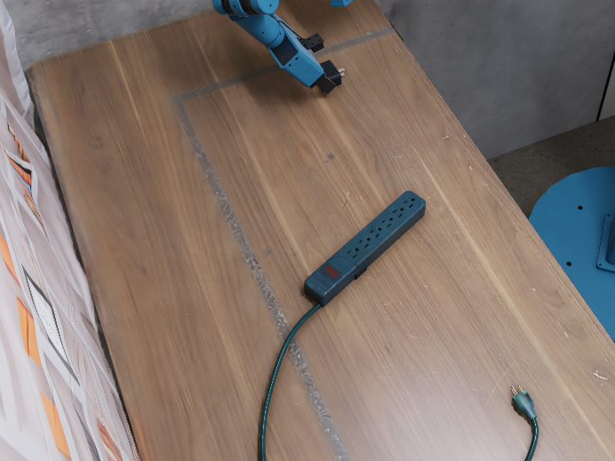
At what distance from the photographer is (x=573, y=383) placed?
4.093ft

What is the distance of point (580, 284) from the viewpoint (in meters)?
2.016

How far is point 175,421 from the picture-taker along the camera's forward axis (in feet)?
4.117

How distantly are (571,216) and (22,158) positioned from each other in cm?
142.1

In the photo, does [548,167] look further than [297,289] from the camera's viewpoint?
Yes

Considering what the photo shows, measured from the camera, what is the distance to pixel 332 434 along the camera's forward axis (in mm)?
1226

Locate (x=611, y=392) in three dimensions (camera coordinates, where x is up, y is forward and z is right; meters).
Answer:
(-0.246, 1.235, 0.462)

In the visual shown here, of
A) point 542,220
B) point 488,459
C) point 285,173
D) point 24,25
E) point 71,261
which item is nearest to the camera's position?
point 488,459

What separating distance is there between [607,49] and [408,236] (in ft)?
4.478

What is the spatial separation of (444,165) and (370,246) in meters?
0.249

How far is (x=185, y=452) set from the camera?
1.226m

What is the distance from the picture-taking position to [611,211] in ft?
7.013

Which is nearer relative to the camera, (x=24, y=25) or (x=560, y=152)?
(x=24, y=25)

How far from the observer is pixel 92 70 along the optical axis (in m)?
1.712

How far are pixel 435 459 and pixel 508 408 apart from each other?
0.140m

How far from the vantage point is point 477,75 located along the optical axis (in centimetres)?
230.0

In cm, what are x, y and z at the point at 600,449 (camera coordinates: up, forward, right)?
(-32.0, 118.5, 42.6)
